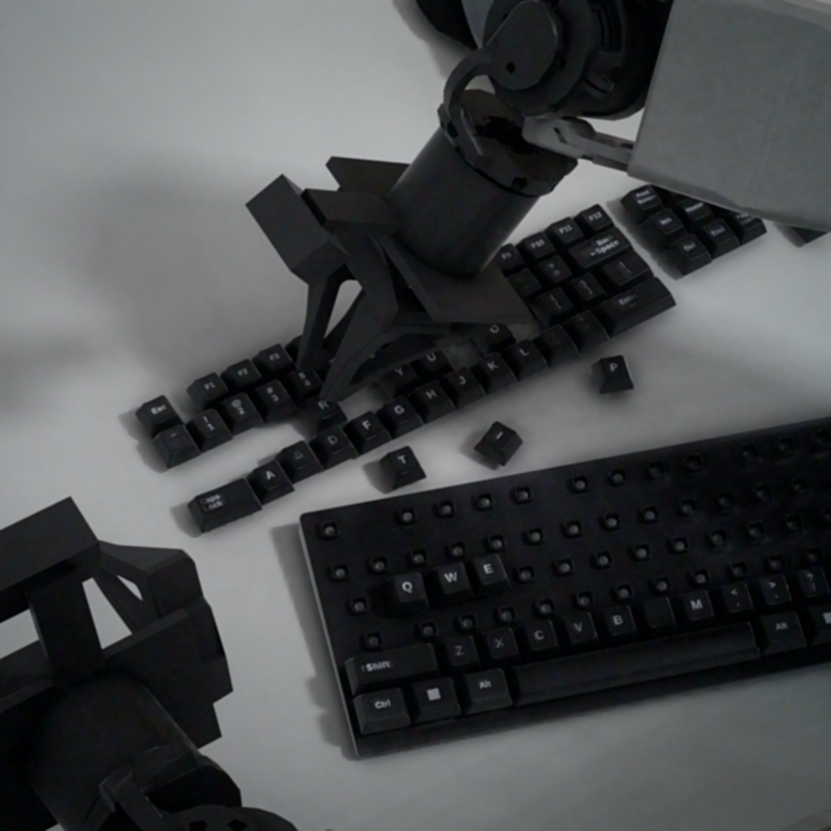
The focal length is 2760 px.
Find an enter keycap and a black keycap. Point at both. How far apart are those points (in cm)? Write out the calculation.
Enter keycap: at (656, 294), depth ≈ 140.6 cm
Black keycap: at (208, 503), depth ≈ 132.4 cm
Gap in the image plane ≈ 24.6 cm
Depth gap = 140.6 − 132.4 = 8.2 cm
Distance = √(gap in the image plane² + depth gap²) = √(24.6² + 8.2²) = 25.9 cm
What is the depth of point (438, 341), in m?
1.316
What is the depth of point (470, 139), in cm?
123.1
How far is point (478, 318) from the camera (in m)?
1.272
